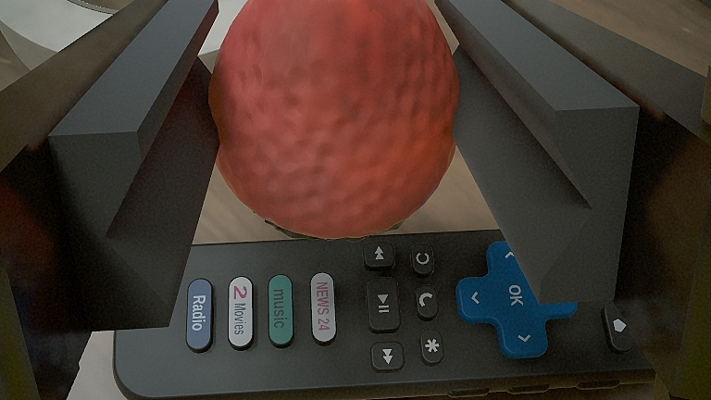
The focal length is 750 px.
**Which one's nearer, the point at <101, 168> or the red strawberry seen at <309, 160>?**
The point at <101, 168>.

**which is nearer, the point at <99, 268> or the point at <463, 319>**
The point at <99, 268>.

**If I'm looking through this camera, how far away is the point at <225, 229>?**
Approx. 0.210 metres.

